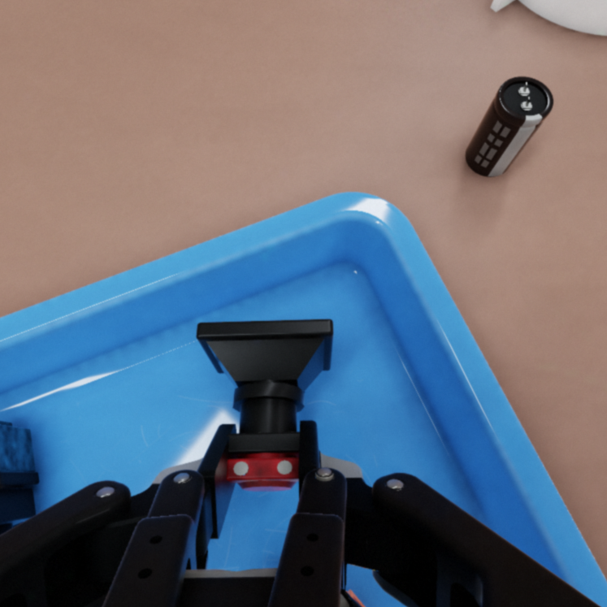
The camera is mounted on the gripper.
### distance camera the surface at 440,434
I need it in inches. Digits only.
7.8

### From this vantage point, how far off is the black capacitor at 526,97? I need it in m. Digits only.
0.206

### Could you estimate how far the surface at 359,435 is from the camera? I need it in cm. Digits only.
20.0

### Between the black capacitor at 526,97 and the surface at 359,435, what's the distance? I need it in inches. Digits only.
7.2

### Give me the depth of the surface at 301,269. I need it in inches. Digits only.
8.6

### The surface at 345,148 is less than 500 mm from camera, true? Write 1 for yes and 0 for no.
1

